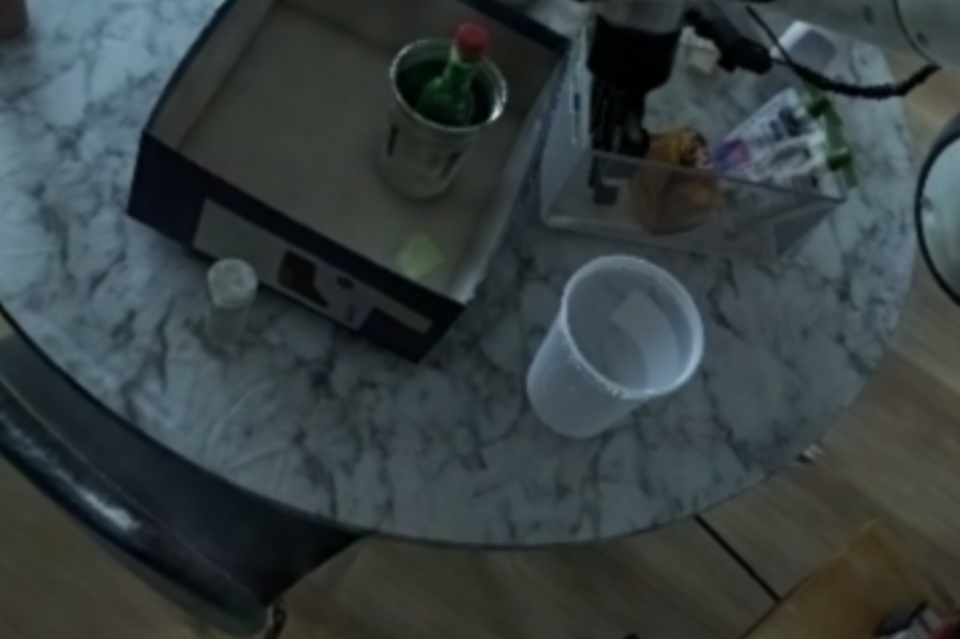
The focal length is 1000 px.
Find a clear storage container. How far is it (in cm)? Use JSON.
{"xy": [584, 180], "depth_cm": 87.8}
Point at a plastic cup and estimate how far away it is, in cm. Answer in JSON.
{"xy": [640, 356], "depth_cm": 84.9}
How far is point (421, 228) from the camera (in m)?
0.905
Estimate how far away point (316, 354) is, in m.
0.824
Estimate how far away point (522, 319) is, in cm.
89.4
